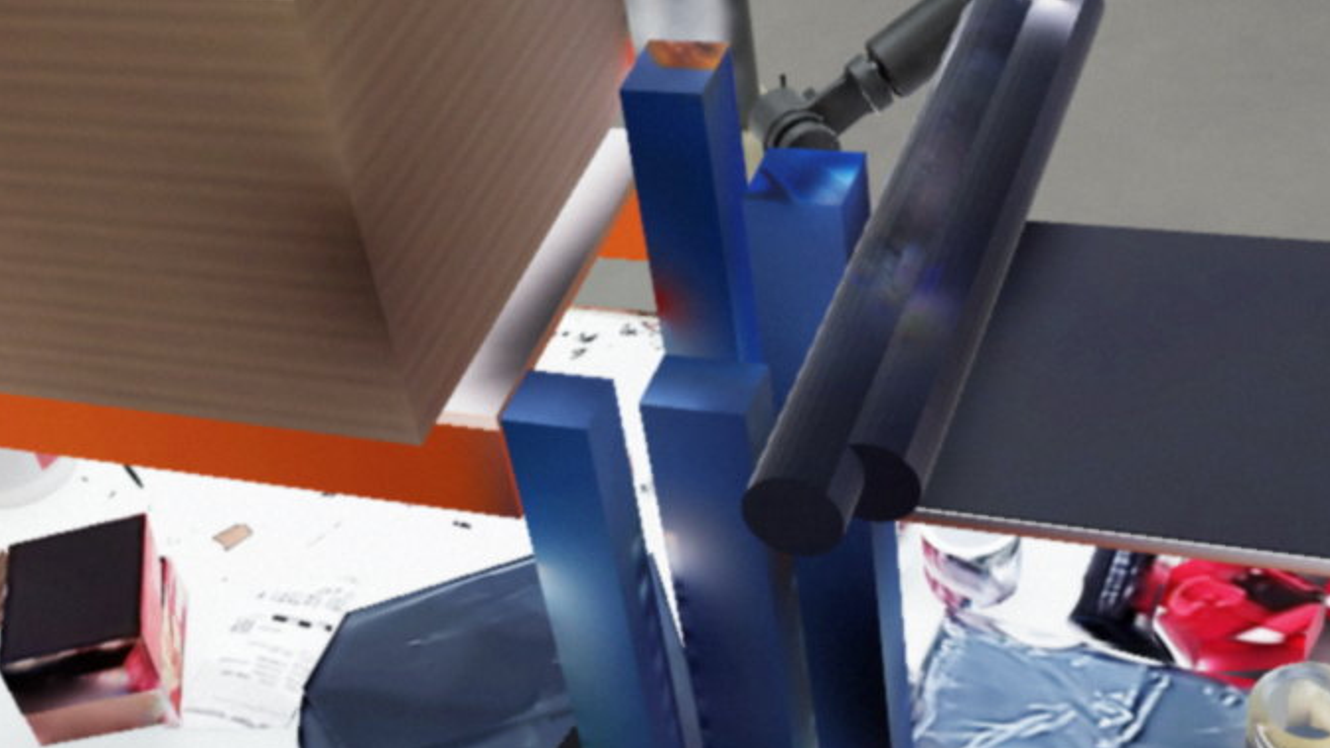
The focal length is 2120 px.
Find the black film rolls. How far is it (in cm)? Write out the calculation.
Pixel: (963, 194)
Edges: (864, 229), (998, 290)
Size in the image = √((998 - 864)² + (290 - 229)²) = 147 px
True size ≈ 9.8 cm
Depth = focal length · true size / size in the image = 2120 · 9.8 / 147 = 141.3 cm
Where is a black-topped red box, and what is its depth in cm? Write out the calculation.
Pixel: (109, 602)
Edges: (0, 630), (161, 598)
Size in the image = √((161 - 0)² + (630 - 598)²) = 164 px
True size ≈ 17.1 cm
Depth = focal length · true size / size in the image = 2120 · 17.1 / 164 = 221.0 cm
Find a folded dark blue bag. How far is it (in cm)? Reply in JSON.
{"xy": [448, 660], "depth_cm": 215.8}
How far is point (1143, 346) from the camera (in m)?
1.377
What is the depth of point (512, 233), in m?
1.423
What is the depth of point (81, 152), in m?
1.270
